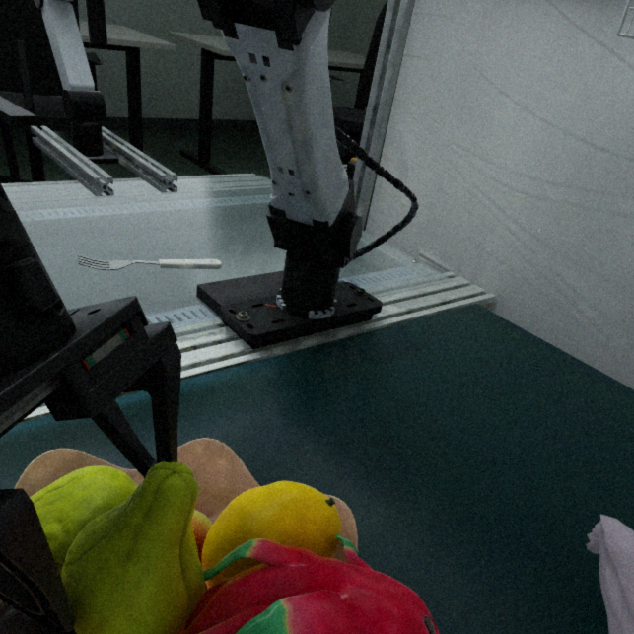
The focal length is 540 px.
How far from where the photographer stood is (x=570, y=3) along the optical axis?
2.373 feet

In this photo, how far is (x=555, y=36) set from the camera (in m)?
0.739

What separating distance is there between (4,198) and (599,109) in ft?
2.291

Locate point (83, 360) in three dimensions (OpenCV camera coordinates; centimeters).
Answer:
(-8.6, 1.9, 19.4)

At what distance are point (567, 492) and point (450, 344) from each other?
9.76 inches

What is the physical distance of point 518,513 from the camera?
425 mm

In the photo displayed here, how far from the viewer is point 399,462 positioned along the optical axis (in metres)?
0.457

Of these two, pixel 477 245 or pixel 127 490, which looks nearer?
pixel 127 490

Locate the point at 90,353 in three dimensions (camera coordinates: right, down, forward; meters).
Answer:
(-0.085, 0.017, 0.199)

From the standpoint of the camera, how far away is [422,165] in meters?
0.915

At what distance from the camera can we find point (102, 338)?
205 millimetres

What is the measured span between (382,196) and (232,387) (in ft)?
1.877

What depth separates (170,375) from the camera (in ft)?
0.796

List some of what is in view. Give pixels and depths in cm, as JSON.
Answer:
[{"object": "green pear", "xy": [141, 559], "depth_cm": 19.7}]

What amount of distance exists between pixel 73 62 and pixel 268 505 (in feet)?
3.372

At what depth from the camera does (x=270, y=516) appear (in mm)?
261

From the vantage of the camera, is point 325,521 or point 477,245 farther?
point 477,245
